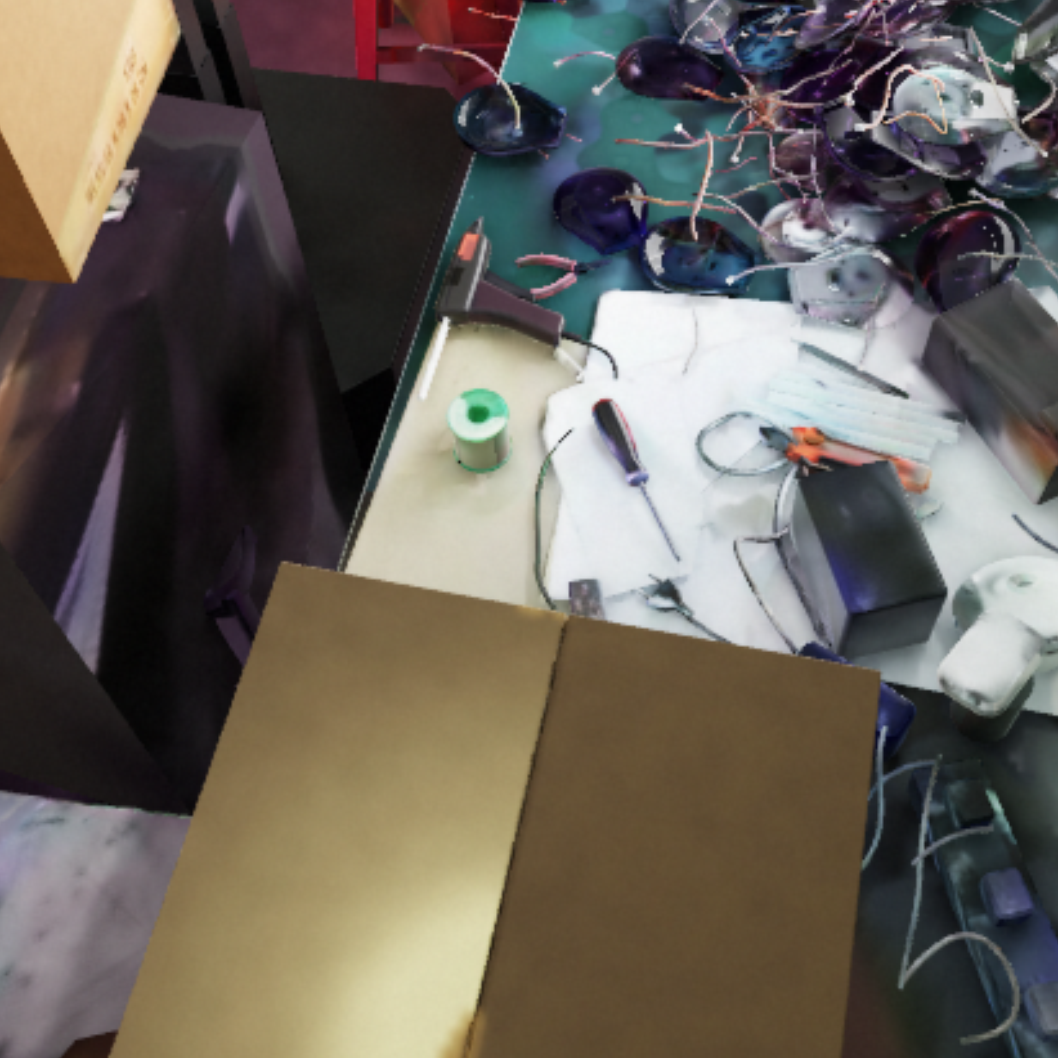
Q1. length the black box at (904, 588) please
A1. ~0.16 m

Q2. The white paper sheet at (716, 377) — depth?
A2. ~1.44 m

